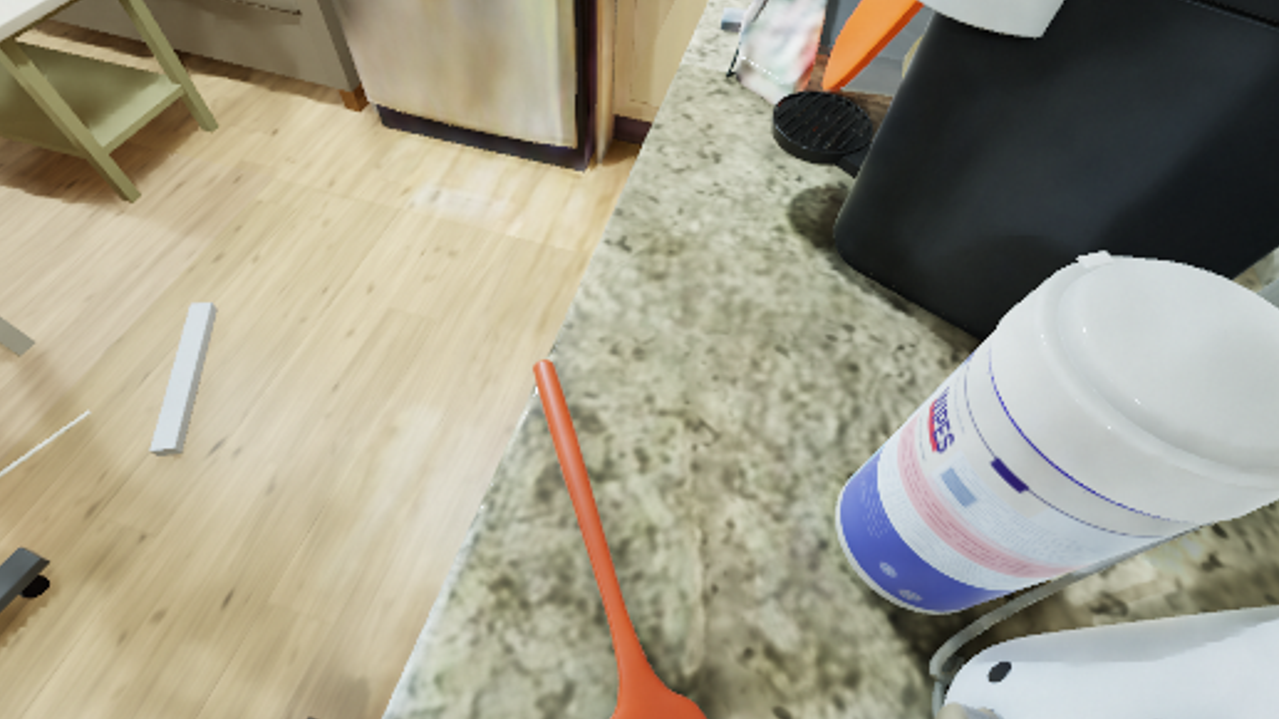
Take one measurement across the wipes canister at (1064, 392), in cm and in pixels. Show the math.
Physical size: about 11.3 cm
Endpoints: (1031, 292), (1119, 555)
Apparent size = sqrt((1119 - 1031)^2 + (555 - 292)^2) = 277 px
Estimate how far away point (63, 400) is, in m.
1.367
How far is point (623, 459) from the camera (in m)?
0.399
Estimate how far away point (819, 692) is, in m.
0.327
